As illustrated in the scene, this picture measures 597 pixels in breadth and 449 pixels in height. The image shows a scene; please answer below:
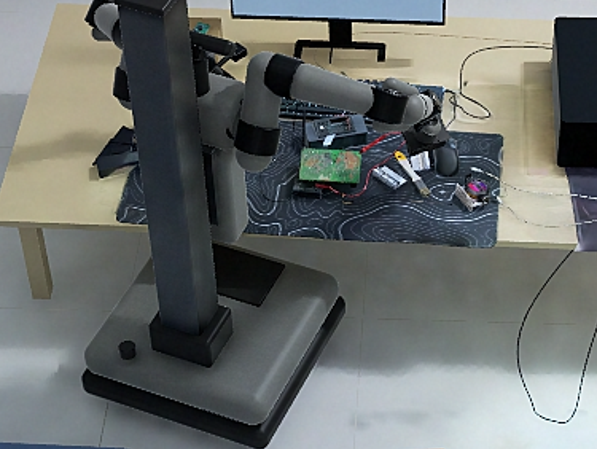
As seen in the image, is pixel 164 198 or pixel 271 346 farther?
pixel 271 346

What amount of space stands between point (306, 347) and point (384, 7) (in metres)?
0.920

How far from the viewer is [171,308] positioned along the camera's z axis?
4146 mm

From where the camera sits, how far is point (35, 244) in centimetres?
451.8

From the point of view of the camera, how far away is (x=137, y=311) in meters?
4.355

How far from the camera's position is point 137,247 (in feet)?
15.679

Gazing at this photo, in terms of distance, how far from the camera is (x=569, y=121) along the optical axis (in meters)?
4.335

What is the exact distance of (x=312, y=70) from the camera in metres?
3.798

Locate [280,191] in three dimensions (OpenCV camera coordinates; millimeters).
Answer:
(-42, -79, 4414)

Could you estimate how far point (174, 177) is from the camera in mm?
3831

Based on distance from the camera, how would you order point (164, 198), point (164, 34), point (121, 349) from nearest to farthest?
point (164, 34)
point (164, 198)
point (121, 349)

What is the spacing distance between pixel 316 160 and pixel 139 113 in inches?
30.38

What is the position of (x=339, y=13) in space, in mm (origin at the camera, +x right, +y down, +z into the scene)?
(106, -539, 4644)

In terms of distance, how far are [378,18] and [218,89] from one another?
875 mm

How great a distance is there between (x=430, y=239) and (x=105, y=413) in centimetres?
88.5

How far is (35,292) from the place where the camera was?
4.643 m

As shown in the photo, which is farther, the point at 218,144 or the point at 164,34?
the point at 218,144

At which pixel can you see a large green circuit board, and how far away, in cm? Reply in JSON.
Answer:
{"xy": [319, 161], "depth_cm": 441.3}
